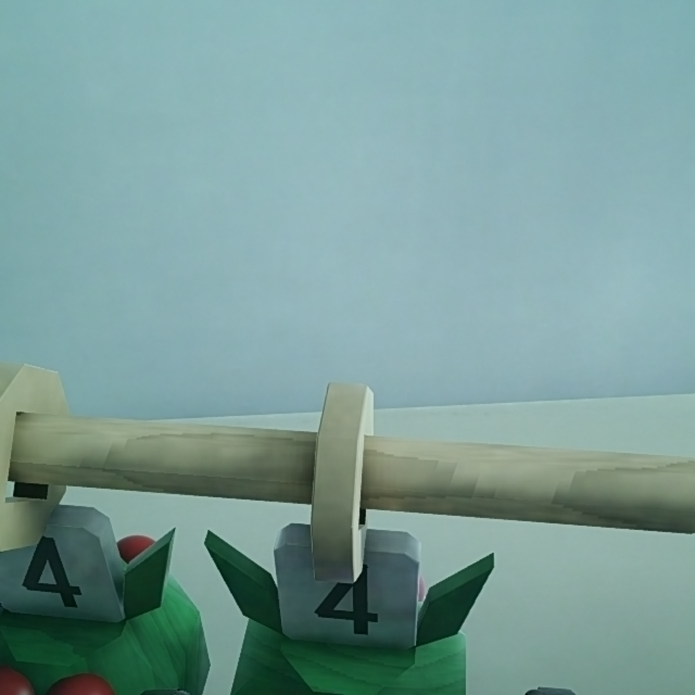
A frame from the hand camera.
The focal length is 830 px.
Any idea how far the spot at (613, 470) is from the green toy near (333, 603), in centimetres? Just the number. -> 4.5
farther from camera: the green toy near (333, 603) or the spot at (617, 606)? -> spot at (617, 606)
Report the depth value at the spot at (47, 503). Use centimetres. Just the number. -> 11.6
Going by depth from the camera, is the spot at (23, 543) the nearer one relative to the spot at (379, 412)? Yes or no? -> Yes.
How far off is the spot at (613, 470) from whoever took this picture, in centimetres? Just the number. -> 9.8
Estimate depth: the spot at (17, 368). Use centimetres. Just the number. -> 10.7
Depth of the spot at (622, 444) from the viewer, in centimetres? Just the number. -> 33.6
